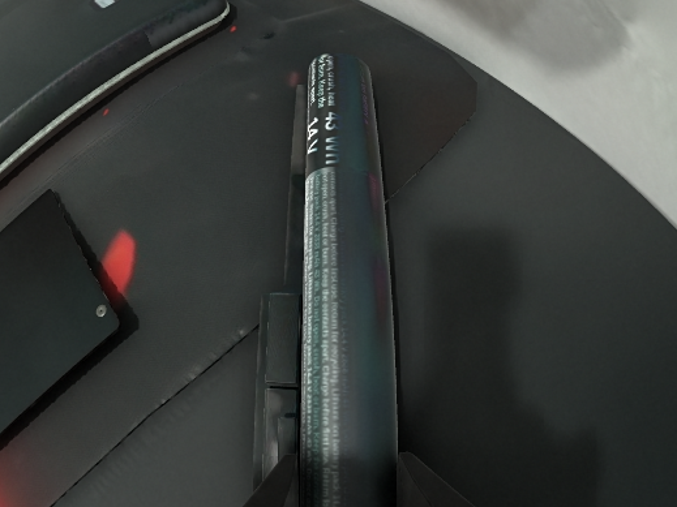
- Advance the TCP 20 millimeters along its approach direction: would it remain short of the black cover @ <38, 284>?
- Yep.
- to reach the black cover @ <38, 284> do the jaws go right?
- Nope.
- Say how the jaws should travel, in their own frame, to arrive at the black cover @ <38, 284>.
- Left: 106 millimeters / up: 34 millimeters / forward: 39 millimeters.
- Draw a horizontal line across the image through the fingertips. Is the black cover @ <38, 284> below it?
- Nope.
